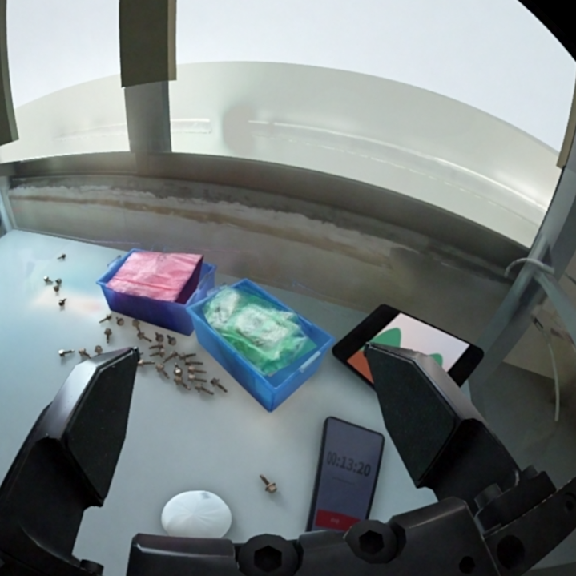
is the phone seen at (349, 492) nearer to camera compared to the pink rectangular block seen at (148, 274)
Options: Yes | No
Yes
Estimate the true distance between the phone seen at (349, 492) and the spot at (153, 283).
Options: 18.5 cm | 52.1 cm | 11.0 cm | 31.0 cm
31.0 cm
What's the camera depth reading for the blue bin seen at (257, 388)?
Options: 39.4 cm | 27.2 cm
27.2 cm
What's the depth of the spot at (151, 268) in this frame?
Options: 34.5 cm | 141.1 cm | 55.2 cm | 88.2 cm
34.5 cm
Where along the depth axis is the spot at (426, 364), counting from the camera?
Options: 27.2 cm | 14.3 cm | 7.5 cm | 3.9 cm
7.5 cm
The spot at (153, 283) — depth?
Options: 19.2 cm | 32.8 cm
32.8 cm
